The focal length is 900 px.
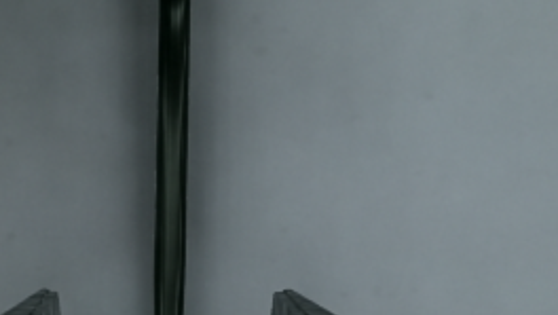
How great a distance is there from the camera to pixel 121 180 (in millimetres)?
170

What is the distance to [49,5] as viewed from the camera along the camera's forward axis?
14.8cm

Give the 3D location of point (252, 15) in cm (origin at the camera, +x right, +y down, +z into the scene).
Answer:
(-0.5, -2.4, 15.5)

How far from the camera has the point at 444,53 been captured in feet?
0.54

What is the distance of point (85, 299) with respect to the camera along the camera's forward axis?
0.607 ft

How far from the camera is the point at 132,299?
0.19 metres

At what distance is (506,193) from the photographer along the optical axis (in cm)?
18.6

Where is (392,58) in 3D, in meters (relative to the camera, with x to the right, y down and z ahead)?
(0.020, -0.018, 0.164)

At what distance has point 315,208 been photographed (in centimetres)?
18.1

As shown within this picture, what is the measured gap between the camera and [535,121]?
177mm

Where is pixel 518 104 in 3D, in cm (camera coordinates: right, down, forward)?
(4.4, -1.0, 17.4)

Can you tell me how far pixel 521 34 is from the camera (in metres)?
0.17
